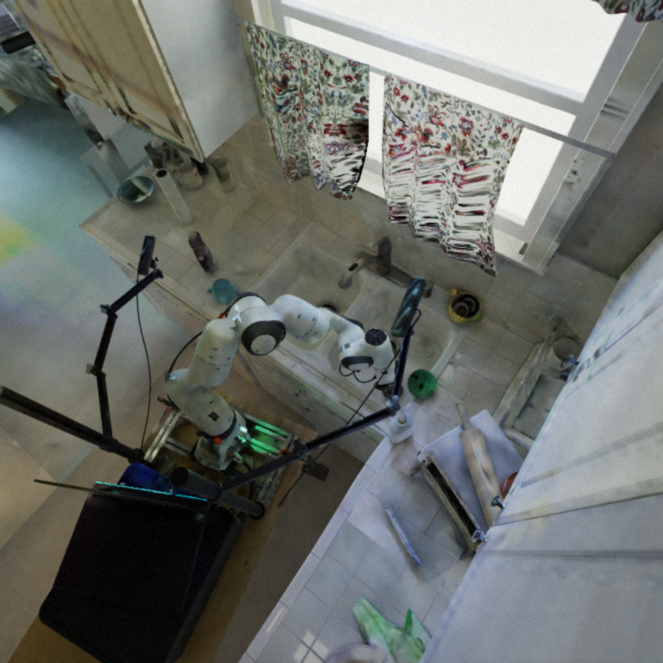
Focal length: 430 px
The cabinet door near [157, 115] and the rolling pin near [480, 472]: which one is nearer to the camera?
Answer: the rolling pin
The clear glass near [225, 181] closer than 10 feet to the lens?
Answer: yes
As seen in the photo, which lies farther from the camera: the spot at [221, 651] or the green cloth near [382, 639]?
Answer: the spot at [221, 651]
